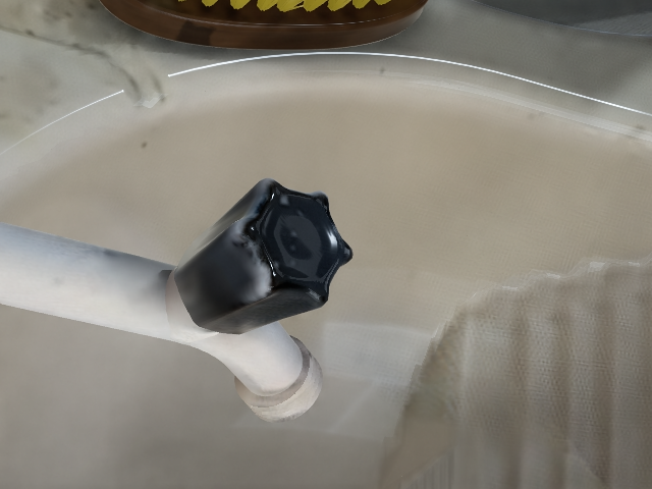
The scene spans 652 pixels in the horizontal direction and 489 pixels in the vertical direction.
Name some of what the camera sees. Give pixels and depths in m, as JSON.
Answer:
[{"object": "white tap", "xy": [264, 249], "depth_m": 0.443}]

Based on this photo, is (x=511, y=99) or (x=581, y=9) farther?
(x=581, y=9)

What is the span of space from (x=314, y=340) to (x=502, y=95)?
127 mm

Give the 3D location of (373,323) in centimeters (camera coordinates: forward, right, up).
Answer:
(81.7, 1.8, -3.1)

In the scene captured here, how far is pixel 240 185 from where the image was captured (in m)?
0.761

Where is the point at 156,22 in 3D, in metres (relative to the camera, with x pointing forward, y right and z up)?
(0.707, -0.057, 0.075)

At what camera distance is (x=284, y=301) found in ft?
1.476

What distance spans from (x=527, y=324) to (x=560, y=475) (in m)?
0.067

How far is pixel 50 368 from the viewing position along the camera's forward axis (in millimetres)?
754

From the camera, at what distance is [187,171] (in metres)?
0.743

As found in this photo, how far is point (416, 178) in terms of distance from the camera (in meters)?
0.781

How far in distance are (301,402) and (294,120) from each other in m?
0.257

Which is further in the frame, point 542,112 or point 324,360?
point 324,360

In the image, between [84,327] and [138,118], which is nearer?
[138,118]

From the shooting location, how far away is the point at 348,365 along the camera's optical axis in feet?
2.691

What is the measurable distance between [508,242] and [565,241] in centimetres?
2.2

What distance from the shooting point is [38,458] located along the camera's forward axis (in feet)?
2.494

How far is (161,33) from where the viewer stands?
27.96 inches
